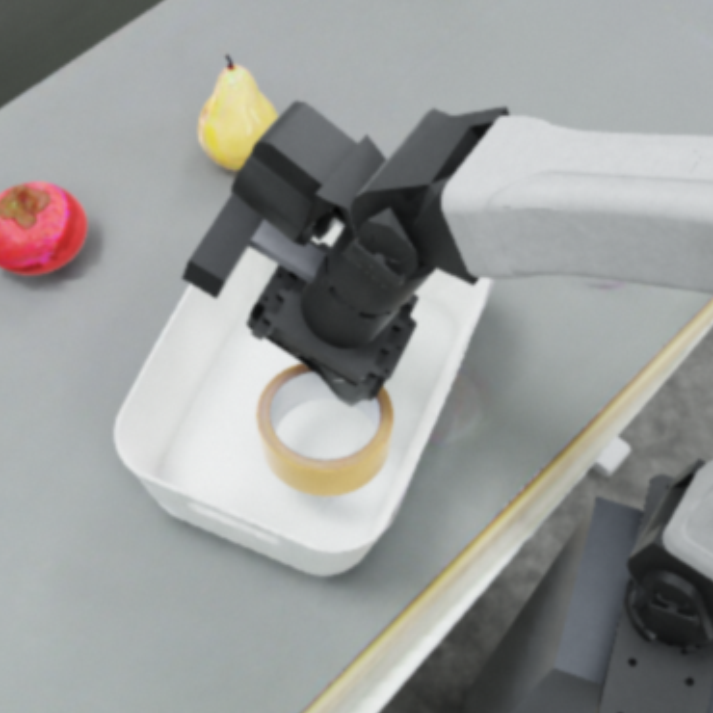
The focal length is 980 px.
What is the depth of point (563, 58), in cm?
96.5
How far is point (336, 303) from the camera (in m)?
0.589
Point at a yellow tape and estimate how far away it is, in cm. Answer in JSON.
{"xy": [359, 473], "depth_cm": 68.7}
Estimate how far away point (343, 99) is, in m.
0.944
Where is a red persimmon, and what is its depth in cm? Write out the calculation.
Pixel: (26, 236)
Endpoints: (32, 181), (32, 275)
Size in the image = 275 - 181 = 94 px
Real size ≈ 7.9 cm
Depth = focal length · real size / size in the image = 980 · 7.9 / 94 = 82.4 cm
